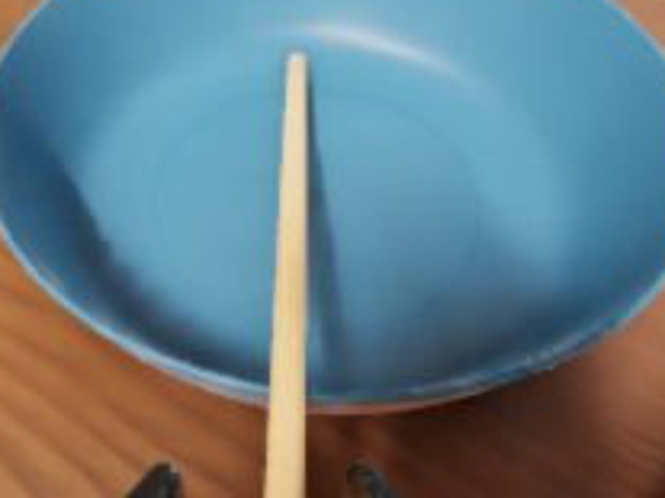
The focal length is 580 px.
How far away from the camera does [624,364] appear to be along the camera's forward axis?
18.8 centimetres

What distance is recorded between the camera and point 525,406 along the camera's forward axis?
0.175 meters

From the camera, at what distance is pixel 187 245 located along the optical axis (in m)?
0.193

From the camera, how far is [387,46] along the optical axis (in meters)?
0.258

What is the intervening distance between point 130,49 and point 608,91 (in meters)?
0.168

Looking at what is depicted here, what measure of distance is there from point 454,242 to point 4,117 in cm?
14.9

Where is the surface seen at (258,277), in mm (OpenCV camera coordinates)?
(-26, 11, 188)

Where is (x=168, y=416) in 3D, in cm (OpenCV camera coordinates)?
(-4.9, 4.9, 15.8)

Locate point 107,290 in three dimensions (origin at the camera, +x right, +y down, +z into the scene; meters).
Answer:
(-0.071, 0.013, 0.170)

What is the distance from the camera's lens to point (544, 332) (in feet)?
0.550

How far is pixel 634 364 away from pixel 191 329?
13.5 centimetres

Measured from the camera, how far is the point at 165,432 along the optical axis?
0.510 ft

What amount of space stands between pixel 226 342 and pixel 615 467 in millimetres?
114

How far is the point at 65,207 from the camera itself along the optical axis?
0.182 meters

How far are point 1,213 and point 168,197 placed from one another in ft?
0.246

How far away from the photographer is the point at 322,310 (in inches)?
7.21

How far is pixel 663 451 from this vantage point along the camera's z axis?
172mm
